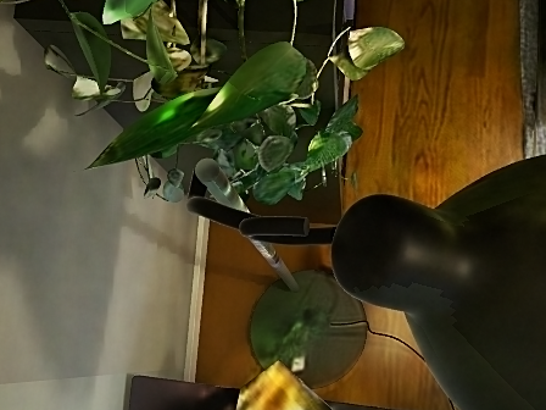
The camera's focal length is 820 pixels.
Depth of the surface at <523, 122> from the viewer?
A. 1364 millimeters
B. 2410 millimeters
B. 2410 millimeters

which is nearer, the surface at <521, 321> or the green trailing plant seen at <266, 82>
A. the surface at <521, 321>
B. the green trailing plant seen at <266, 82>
A. the surface at <521, 321>

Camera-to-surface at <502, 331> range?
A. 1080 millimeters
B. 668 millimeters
B. 668 millimeters

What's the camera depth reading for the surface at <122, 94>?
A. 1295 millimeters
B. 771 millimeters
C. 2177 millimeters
A. 1295 millimeters

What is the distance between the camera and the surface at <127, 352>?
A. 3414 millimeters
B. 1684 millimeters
B. 1684 millimeters

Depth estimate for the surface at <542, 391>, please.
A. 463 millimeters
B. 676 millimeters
B. 676 millimeters

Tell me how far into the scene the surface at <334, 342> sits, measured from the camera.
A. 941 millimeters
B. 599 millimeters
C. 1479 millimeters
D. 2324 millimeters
D. 2324 millimeters

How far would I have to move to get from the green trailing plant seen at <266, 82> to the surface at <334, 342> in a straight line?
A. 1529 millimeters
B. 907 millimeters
A. 1529 millimeters

